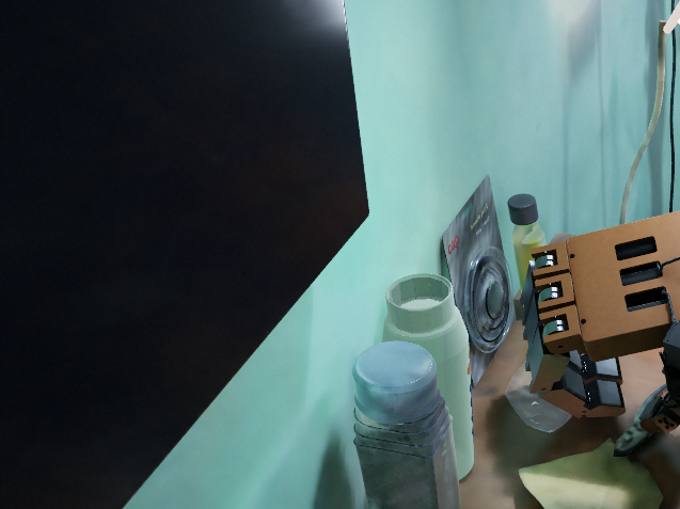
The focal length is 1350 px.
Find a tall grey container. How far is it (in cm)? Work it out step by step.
Position in the image: (423, 445)
Edge pixels: (358, 462), (455, 451)
Size in the image = √((455 − 358)² + (462 − 451)²) = 98 px
True size ≈ 8.6 cm
Distance = focal length × true size ÷ size in the image = 1350 × 8.6 ÷ 98 = 118.5 cm
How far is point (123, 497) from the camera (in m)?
0.77
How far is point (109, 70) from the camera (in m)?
0.70
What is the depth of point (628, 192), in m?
1.41
